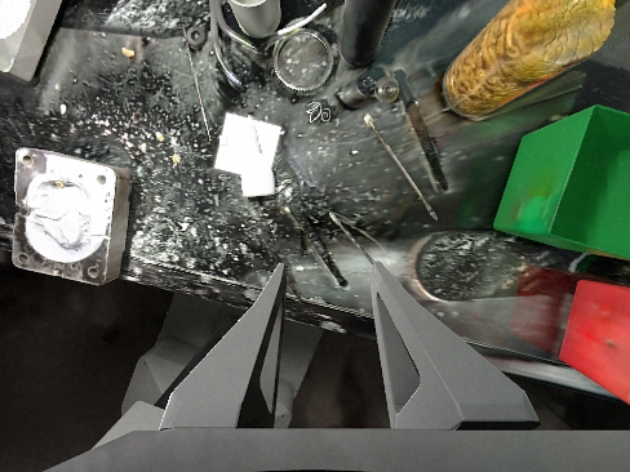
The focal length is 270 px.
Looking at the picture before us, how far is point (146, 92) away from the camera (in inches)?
13.04

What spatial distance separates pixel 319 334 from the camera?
0.886 metres

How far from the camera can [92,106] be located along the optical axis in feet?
1.089

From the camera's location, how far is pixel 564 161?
0.266m

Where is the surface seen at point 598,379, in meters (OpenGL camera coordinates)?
(0.326, -0.165, -0.313)

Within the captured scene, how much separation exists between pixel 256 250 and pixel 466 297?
28.5 cm

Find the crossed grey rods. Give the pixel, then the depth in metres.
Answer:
[218, 14], 0.314 metres

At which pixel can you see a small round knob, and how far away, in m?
[385, 92], 0.327 m

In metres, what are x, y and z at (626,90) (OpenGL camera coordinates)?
(0.390, 0.182, -0.337)

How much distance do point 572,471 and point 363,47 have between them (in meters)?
0.354

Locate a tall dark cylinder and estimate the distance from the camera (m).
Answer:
(373,10), 0.239 m

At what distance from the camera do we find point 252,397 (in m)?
0.075

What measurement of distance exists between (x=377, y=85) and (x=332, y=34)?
3.35 inches

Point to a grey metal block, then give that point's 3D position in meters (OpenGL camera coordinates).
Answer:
(71, 226), at (-0.275, 0.011, -0.299)

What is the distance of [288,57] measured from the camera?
12.85 inches

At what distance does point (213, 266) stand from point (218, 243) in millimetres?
32

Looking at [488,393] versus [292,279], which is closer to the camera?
[488,393]

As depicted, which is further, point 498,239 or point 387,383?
point 498,239

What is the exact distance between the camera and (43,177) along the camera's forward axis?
0.958ft

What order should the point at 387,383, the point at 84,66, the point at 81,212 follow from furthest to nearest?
the point at 84,66 → the point at 81,212 → the point at 387,383

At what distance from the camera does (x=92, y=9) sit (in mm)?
322
